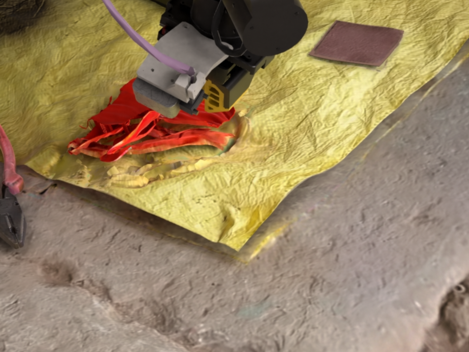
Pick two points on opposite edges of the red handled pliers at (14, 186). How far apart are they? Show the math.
True size ≈ 2.0 cm
Edge pixels: (1, 186), (23, 186)
Apparent size = 23 - 1 = 22 px
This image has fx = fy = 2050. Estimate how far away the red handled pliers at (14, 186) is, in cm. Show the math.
Depth = focal length * true size / apparent size = 2050 * 2.0 / 22 = 186.4 cm
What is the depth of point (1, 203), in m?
1.864
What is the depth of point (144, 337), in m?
1.706
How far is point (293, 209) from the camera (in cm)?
178.9
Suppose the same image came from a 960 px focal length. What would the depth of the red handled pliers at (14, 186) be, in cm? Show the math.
Depth = focal length * true size / apparent size = 960 * 2.0 / 22 = 87.3 cm
